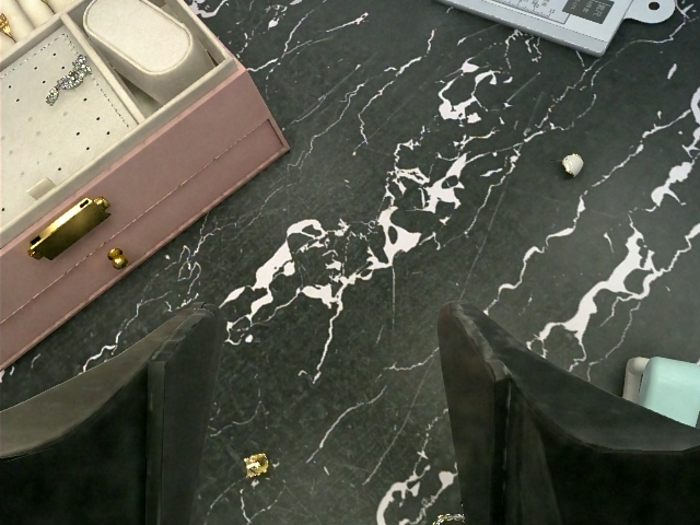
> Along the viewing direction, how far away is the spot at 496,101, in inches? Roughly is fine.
14 inches
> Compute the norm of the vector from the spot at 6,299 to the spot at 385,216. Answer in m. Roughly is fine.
0.20 meters
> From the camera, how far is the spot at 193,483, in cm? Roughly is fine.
13 centimeters
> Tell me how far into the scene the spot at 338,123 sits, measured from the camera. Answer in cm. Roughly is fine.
38 centimeters
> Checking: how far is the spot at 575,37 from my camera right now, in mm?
362 millimeters
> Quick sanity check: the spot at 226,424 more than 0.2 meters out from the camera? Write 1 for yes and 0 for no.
1
